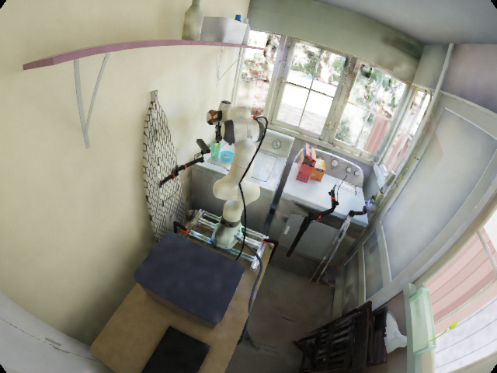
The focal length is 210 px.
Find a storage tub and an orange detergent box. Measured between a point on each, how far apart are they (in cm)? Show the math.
Storage tub: pixel (186, 286), depth ≈ 81.4 cm
Orange detergent box: pixel (307, 155), depth ≈ 154.7 cm
Difference in the image plane ≈ 97.9 cm
Depth difference = 154.7 - 81.4 = 73.3 cm
Straight-line distance = √(difference in the image plane² + depth difference²) = √(97.9² + 73.3²) = 122.3 cm
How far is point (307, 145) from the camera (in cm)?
169.4
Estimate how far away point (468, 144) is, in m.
0.664
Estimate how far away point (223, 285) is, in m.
0.856
